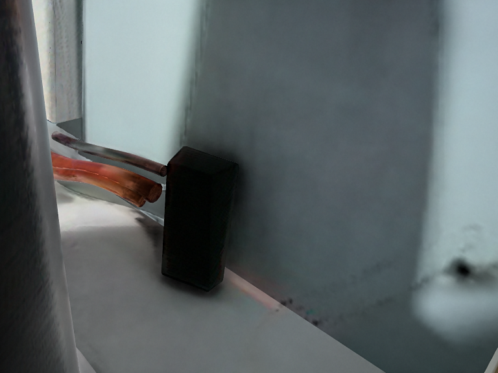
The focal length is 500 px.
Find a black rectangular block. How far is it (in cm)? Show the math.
Pixel: (197, 217)
Edges: (186, 284), (205, 152)
Apparent size = sqrt((205 - 186)**2 + (284 - 152)**2) = 133 px
Physical size ~ 5.2 cm
Depth = focal length * physical size / apparent size = 500 * 5.2 / 133 = 19.5 cm
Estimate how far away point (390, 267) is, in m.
0.16
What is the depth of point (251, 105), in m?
0.17
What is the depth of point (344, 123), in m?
0.15
